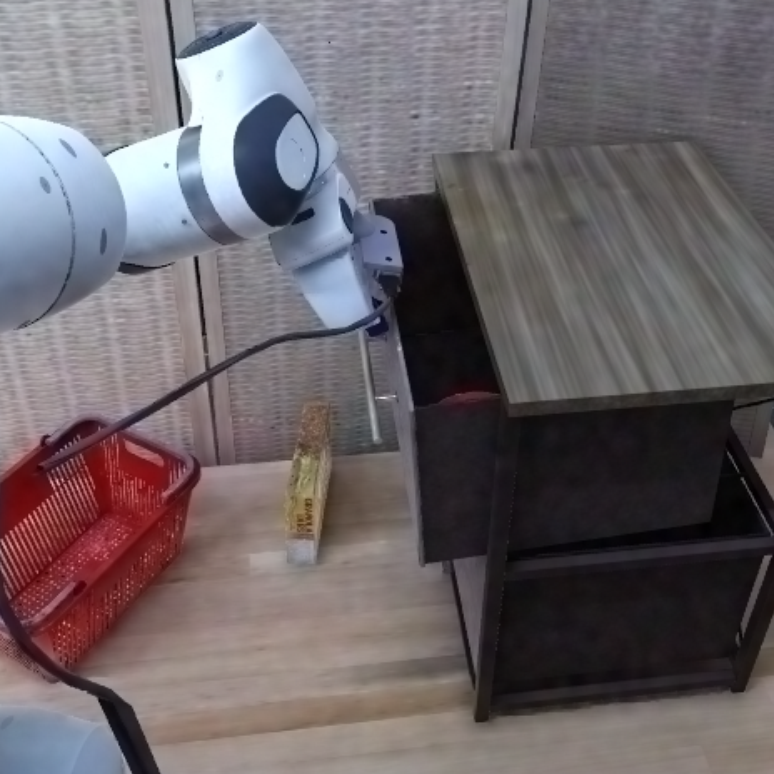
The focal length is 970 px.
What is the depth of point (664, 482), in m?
0.88
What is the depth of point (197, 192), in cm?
69.3
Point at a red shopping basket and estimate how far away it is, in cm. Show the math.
Position in the image: (19, 489)
Edges: (18, 460), (151, 585)
Span in the image = sqrt((151 - 18)**2 + (585 - 460)**2) = 183 px
Physical span ~ 21.4 cm
Distance = focal length * physical span / span in the image = 970 * 21.4 / 183 = 113.4 cm
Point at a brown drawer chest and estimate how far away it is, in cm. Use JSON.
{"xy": [639, 287], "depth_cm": 87.2}
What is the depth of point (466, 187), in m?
1.01
